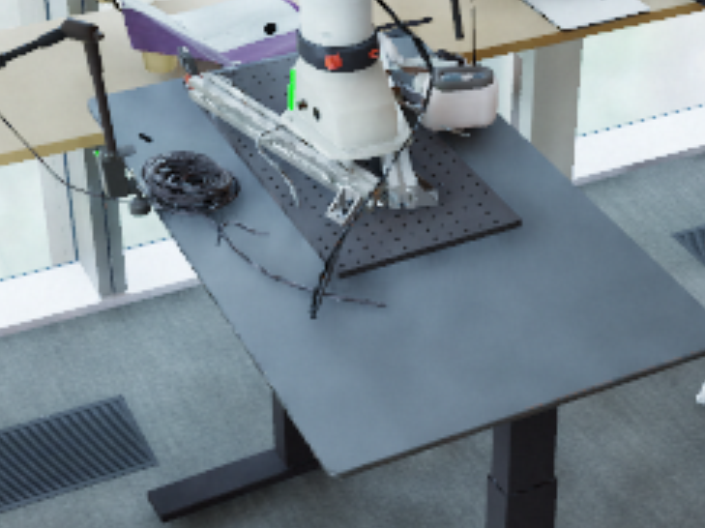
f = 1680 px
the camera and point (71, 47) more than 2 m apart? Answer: Yep
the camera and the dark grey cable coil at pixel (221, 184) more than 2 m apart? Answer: Yep
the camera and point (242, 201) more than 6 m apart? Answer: Nope
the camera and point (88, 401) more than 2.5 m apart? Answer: Yep
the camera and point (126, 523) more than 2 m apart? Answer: Yep
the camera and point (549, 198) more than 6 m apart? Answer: Nope
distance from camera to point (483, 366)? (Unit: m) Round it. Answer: 2.2 m
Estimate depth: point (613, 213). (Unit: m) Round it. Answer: 4.0 m
